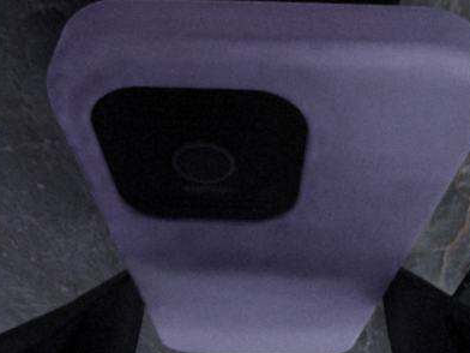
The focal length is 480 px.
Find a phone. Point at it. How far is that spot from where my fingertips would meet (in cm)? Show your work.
Where the fingertips would meet: at (260, 262), depth ≈ 14.4 cm
Phone: at (223, 225), depth ≈ 10.7 cm
Ahead = object depth − fingertip depth = 10.7 − 14.4 = -3.7 cm
Right of the fingertips ≈ -0.8 cm
Down from the fingertips ≈ -1.2 cm
Total distance = √(ahead² + right² + down²) = √((-3.7)² + (-0.8)² + (-1.2)²) = 4.0 cm
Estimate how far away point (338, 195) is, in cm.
9.8
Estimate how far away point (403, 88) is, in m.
0.074
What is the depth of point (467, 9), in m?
0.154
